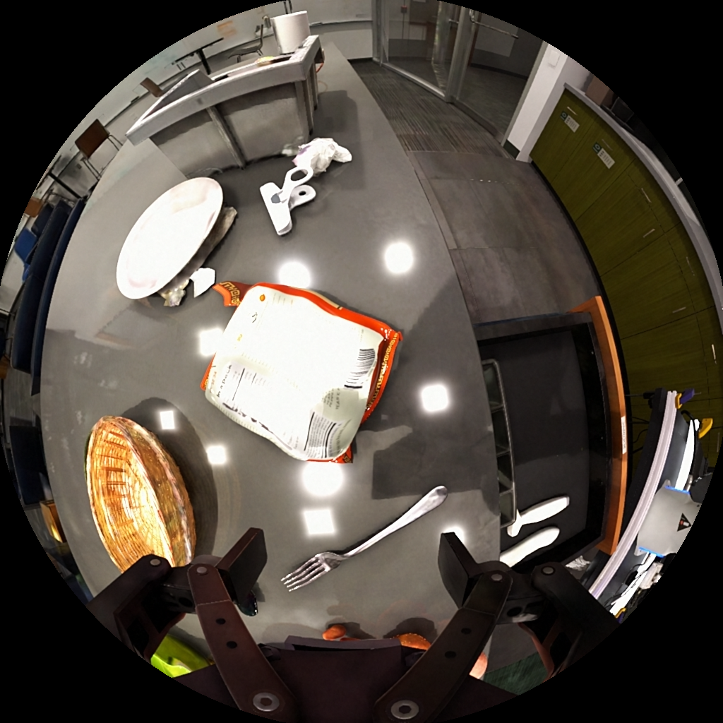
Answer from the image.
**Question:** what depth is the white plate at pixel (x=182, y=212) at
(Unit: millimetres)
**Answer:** 288 mm

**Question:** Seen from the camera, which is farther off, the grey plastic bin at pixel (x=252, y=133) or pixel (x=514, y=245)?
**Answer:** pixel (x=514, y=245)

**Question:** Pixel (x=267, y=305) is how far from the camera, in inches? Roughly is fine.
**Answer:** 9 in

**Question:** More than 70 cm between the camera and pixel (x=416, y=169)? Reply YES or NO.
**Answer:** YES

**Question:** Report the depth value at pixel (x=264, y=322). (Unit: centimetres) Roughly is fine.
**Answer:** 22 cm

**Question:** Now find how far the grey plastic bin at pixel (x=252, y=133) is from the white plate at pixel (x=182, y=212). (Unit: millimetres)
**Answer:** 166 mm

